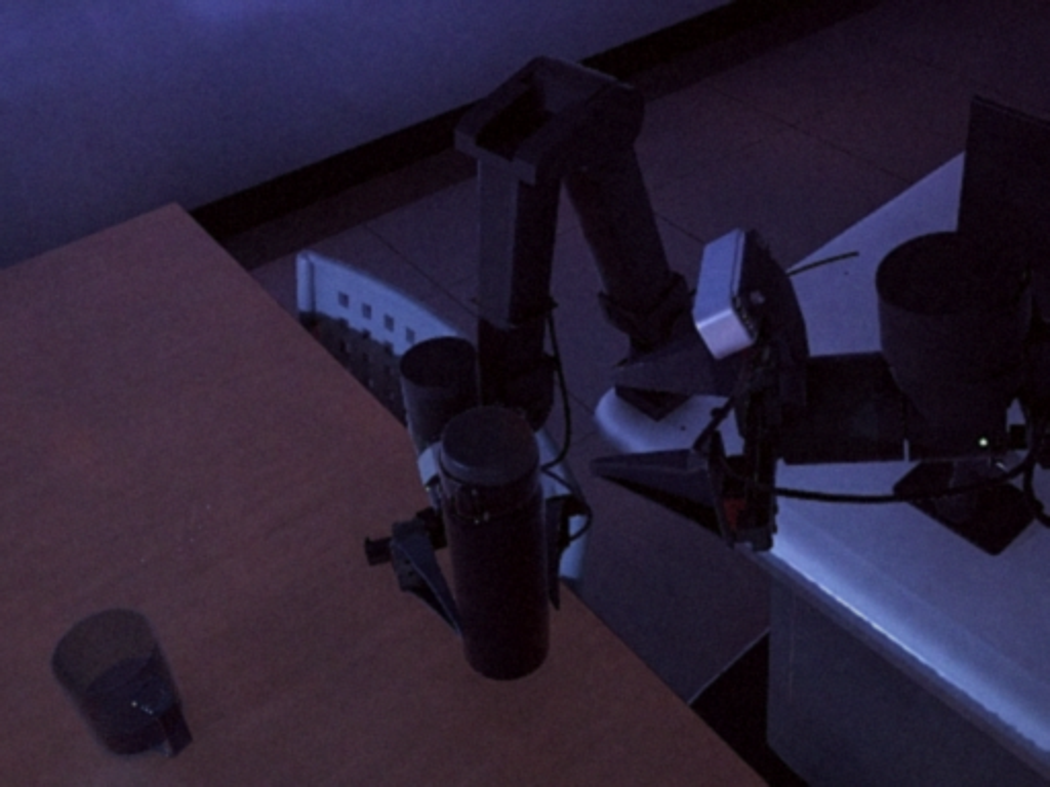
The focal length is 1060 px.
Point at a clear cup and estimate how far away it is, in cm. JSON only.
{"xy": [115, 673], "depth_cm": 84.0}
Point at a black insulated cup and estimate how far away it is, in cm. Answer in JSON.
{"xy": [501, 646], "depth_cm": 73.9}
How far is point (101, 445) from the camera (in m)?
1.084
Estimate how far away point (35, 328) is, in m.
1.234
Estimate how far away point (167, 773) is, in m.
0.812
